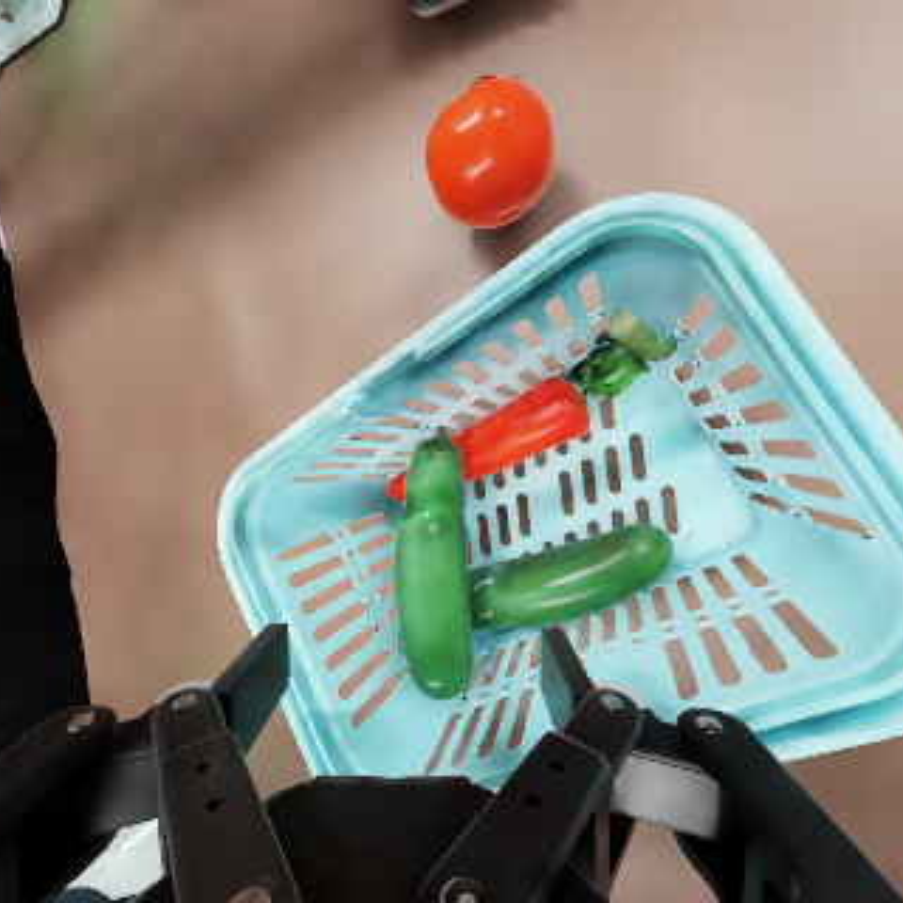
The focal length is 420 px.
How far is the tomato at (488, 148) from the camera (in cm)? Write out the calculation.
Physical span: about 7.3 cm
Opposite edges: (449, 105), (535, 201)
Span in the image = sqrt((535 - 449)^2 + (201 - 105)^2) = 129 px
Distance from the camera = focal length * physical span / span in the image = 420 * 7.3 / 129 = 23.8 cm
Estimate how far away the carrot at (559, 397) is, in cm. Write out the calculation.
Physical span: about 4.4 cm
Opposite edges: (544, 378), (586, 431)
Span in the image = sqrt((586 - 544)^2 + (431 - 378)^2) = 68 px
Distance from the camera = focal length * physical span / span in the image = 420 * 4.4 / 68 = 27.2 cm
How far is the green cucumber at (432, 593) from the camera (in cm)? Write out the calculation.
Physical span: about 16.1 cm
Opposite edges: (423, 440), (439, 699)
Span in the image = sqrt((439 - 423)^2 + (699 - 440)^2) = 259 px
Distance from the camera = focal length * physical span / span in the image = 420 * 16.1 / 259 = 26.1 cm
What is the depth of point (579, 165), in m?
0.296
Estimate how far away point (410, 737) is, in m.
0.239
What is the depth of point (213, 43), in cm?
41.5
